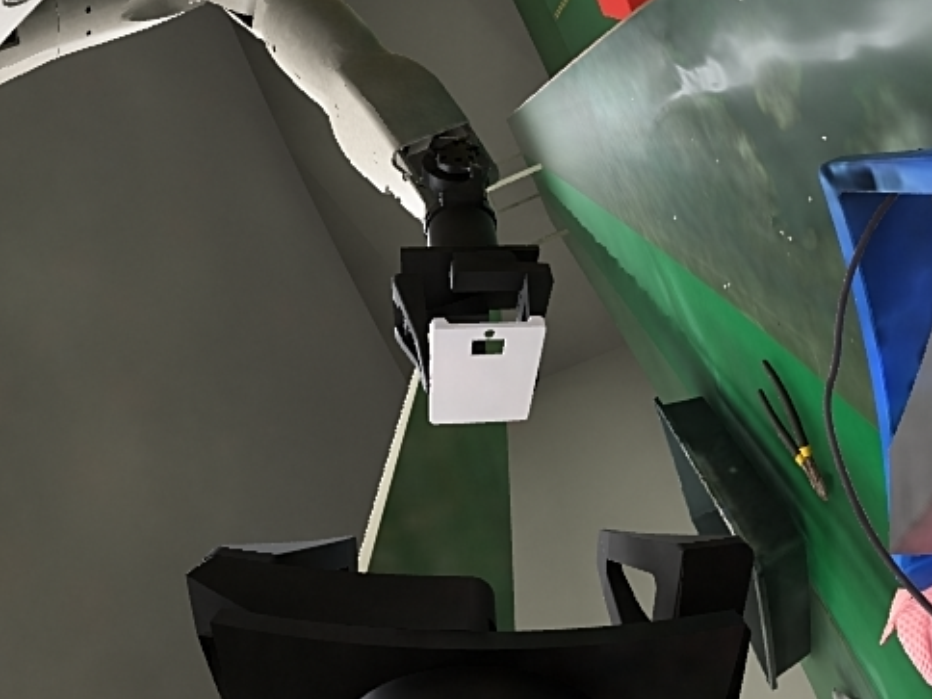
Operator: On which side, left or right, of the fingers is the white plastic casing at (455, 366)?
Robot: left
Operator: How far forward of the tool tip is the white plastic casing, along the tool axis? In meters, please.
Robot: 0.147
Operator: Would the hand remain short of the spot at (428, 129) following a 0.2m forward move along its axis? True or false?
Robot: True
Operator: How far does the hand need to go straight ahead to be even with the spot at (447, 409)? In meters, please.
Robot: 0.170
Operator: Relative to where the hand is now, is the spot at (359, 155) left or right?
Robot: left
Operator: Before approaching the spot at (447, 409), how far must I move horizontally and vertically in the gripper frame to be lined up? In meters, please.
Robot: 0.020 left and 0.018 up
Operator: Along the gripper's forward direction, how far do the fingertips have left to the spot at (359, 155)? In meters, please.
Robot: 0.331
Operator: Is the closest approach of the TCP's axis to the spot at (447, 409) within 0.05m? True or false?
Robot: True
